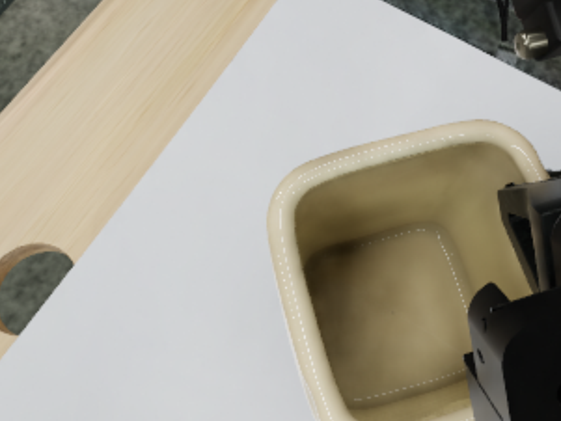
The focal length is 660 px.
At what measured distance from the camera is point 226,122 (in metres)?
0.372

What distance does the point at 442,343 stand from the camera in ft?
0.874

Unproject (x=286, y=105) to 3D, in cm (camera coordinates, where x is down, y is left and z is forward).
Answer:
(-6.1, -0.4, 37.3)

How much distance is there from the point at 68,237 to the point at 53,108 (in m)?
0.082

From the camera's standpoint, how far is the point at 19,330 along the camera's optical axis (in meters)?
1.010

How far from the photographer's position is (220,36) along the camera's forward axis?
1.362ft

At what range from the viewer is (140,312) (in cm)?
34.3

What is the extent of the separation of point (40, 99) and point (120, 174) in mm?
72

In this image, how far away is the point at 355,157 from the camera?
182mm

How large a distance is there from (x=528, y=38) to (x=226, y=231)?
0.270 meters

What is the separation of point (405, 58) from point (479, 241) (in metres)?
0.169

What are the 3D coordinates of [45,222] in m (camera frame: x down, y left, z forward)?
(0.005, 0.130, 0.384)

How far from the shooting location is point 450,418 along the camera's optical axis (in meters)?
0.165

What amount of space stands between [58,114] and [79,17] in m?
0.848

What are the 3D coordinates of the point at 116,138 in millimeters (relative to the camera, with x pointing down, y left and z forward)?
(-43, 96, 398)

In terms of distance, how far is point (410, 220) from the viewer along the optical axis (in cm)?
27.2

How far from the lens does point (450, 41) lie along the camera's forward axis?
1.244 ft
